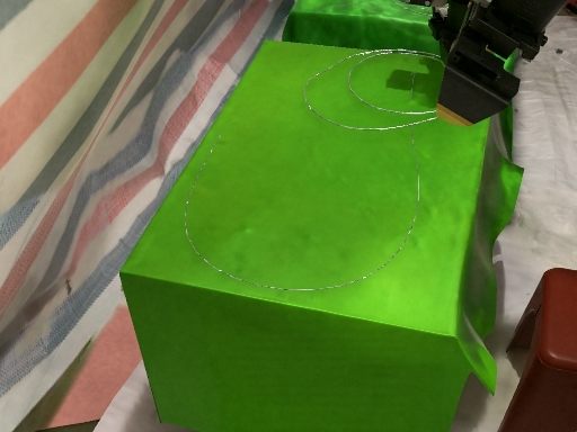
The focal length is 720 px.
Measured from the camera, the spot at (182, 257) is 96 cm away.
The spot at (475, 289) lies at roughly 94 cm from the camera.
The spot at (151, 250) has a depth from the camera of 97 cm.
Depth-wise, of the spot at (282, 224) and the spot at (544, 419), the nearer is the spot at (282, 224).
